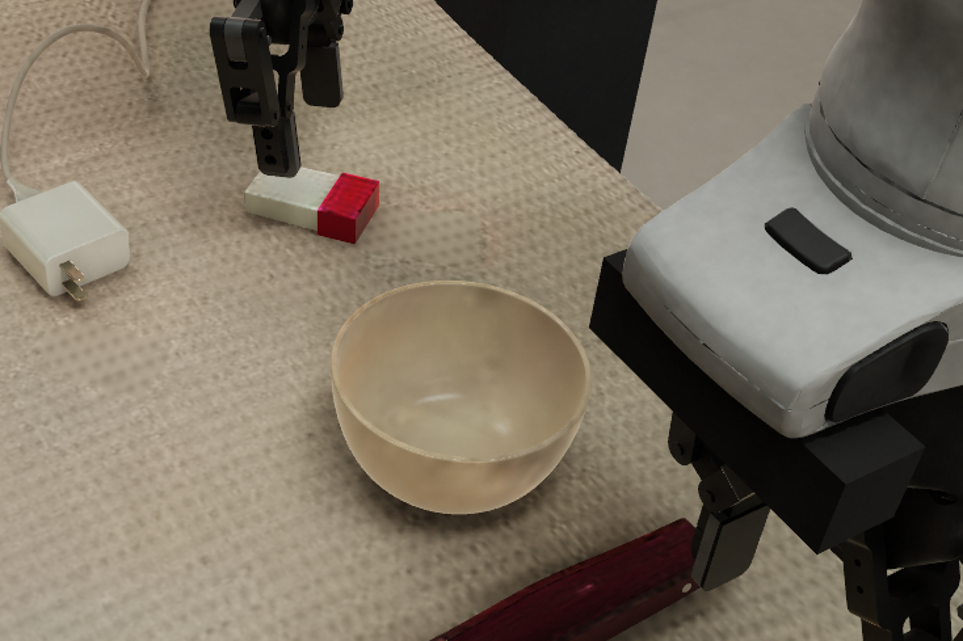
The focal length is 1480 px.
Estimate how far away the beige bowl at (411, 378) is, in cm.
65.1
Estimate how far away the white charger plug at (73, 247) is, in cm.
79.5
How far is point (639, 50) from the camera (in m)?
1.186
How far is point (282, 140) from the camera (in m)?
0.764
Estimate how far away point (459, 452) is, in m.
0.700
